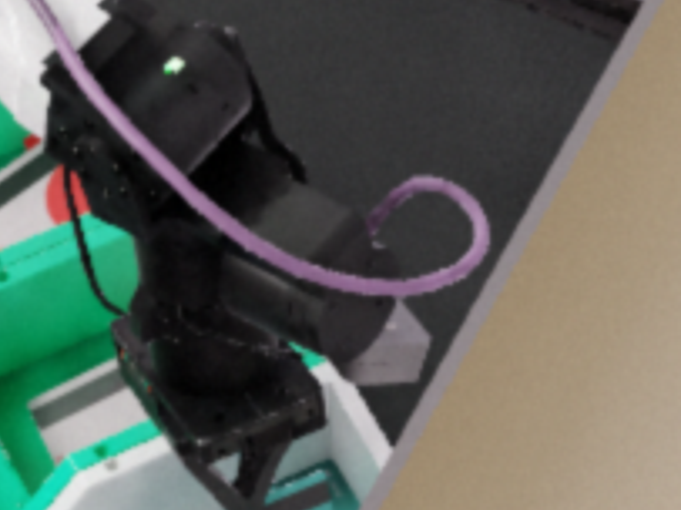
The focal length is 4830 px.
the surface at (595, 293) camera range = 1.50 m.
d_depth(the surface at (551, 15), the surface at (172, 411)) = 0.37 m.
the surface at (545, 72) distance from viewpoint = 2.53 m.
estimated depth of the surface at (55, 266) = 2.37 m.
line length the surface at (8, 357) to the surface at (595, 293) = 0.95 m.
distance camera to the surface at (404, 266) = 2.47 m.
